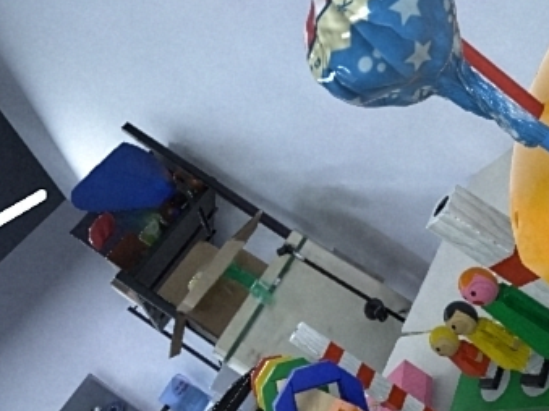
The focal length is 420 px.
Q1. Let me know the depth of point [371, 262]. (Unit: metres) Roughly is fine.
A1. 1.60 m

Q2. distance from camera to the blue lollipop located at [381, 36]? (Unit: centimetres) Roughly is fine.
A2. 6 cm

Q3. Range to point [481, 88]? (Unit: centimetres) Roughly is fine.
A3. 7 cm

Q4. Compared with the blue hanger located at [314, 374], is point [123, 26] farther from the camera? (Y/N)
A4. Y

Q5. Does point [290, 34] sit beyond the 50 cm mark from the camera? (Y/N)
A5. Y

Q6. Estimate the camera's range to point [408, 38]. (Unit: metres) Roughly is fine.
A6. 0.06 m

